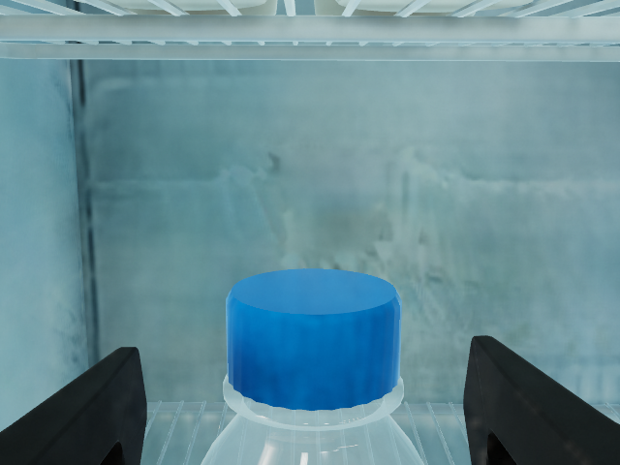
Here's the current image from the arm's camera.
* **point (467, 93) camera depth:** 47 centimeters
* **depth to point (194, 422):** 51 centimeters
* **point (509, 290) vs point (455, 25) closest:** Point (455, 25)
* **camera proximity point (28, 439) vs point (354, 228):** Point (28, 439)
